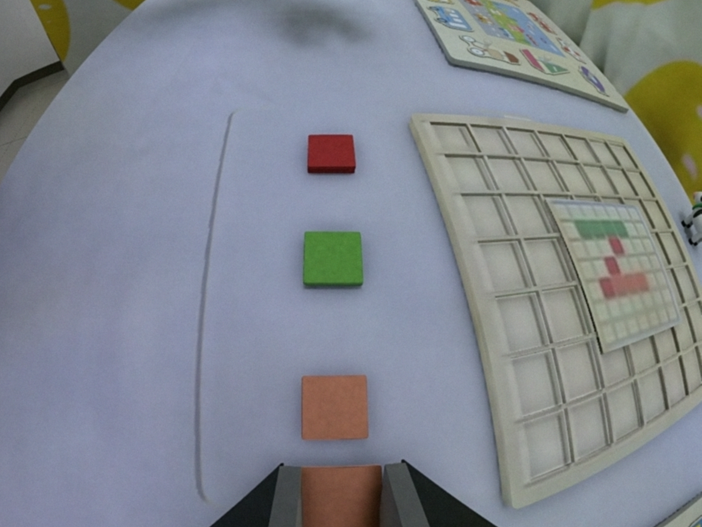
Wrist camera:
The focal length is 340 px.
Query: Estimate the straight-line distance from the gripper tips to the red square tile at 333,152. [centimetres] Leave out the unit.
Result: 16.2
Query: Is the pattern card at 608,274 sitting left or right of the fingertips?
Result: right
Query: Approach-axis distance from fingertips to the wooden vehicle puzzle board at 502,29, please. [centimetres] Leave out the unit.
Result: 21.4
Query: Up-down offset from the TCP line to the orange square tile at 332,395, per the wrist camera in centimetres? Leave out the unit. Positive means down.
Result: -1.6
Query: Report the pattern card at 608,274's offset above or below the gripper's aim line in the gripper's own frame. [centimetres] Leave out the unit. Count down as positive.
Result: -6.1
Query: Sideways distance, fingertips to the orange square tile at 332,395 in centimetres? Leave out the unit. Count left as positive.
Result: 0.2
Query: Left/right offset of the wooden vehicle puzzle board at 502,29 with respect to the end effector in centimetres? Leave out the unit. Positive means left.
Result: -19.8
